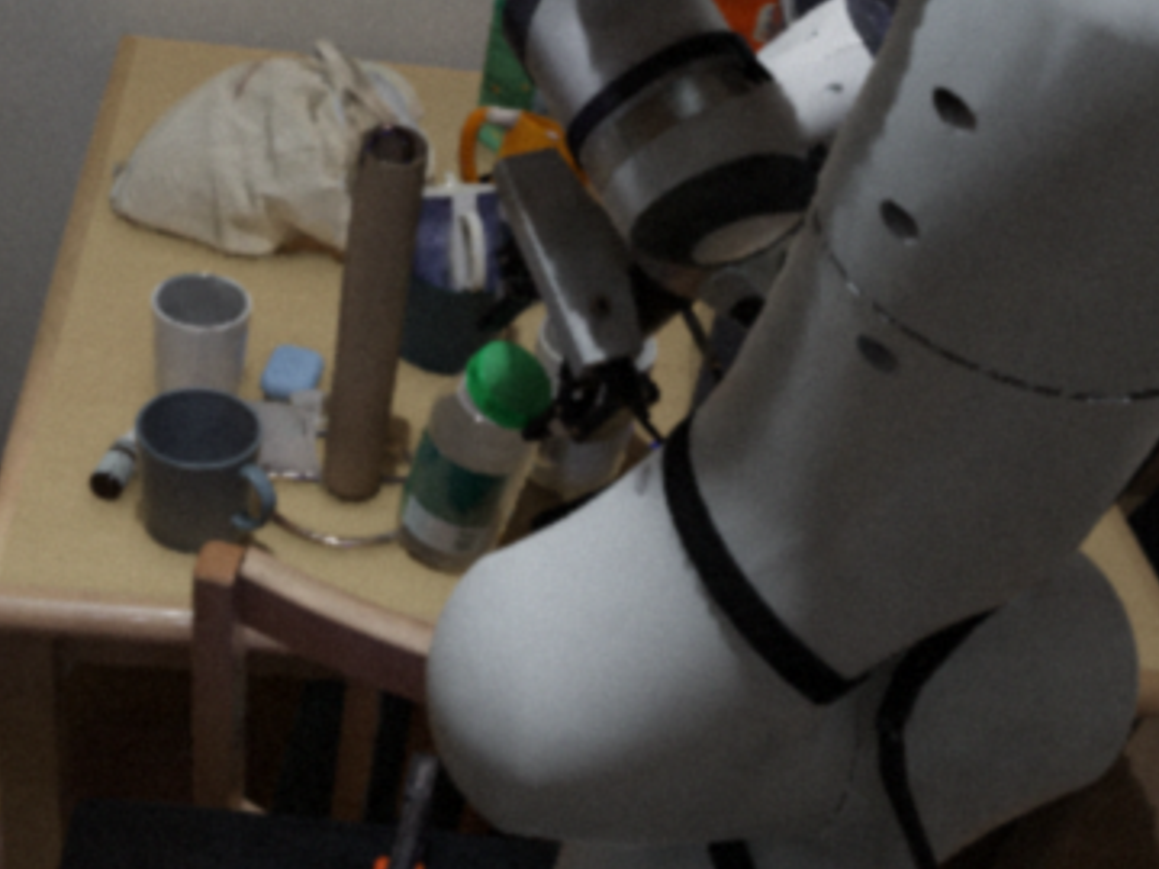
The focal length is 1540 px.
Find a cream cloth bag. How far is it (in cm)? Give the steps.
Position in the image: (297, 123)
Edges: (219, 251), (306, 54)
Apparent size = sqrt((306 - 219)**2 + (251 - 54)**2) = 215 px
Real size ~ 20.8 cm
Distance = focal length * real size / apparent size = 1540 * 20.8 / 215 = 149.0 cm
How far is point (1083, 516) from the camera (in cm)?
41.2
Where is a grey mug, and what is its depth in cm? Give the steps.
Position in the image: (185, 506)
Edges: (138, 476), (256, 461)
Apparent size = sqrt((256 - 138)**2 + (476 - 461)**2) = 119 px
Real size ~ 8.2 cm
Distance = focal length * real size / apparent size = 1540 * 8.2 / 119 = 106.1 cm
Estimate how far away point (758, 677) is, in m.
0.46
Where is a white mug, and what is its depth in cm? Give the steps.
Position in the image: (204, 310)
Edges: (152, 334), (247, 334)
Apparent size = 247 - 152 = 95 px
Real size ~ 7.3 cm
Distance = focal length * real size / apparent size = 1540 * 7.3 / 95 = 118.3 cm
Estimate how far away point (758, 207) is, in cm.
72.8
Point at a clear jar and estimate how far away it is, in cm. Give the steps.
Position in the image: (461, 500)
Edges: (415, 453), (517, 494)
Apparent size = sqrt((517 - 415)**2 + (494 - 453)**2) = 110 px
Real size ~ 7.6 cm
Distance = focal length * real size / apparent size = 1540 * 7.6 / 110 = 106.4 cm
